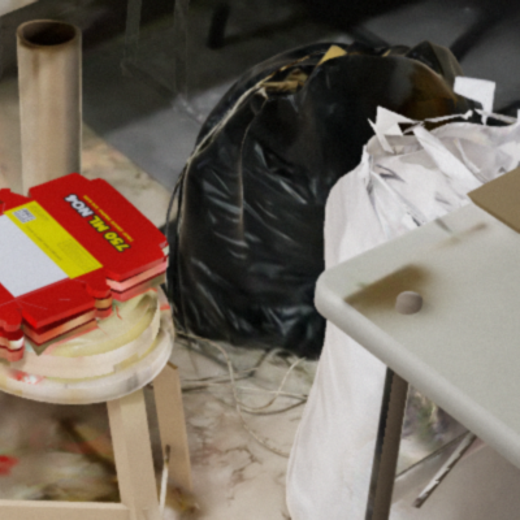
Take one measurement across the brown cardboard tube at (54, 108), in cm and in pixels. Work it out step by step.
Actual size ≈ 9.9 cm
Edge pixels: (19, 108), (81, 108)
Size in the image = 81 − 19 = 62 px
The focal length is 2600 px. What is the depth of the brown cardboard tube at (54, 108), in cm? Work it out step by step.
Distance = focal length × actual size ÷ size in the image = 2600 × 9.9 ÷ 62 = 415.2 cm
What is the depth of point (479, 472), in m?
3.471
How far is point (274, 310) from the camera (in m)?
3.992
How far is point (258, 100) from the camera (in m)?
4.007
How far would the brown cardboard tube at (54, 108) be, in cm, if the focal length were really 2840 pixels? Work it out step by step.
Distance = focal length × actual size ÷ size in the image = 2840 × 9.9 ÷ 62 = 453.5 cm
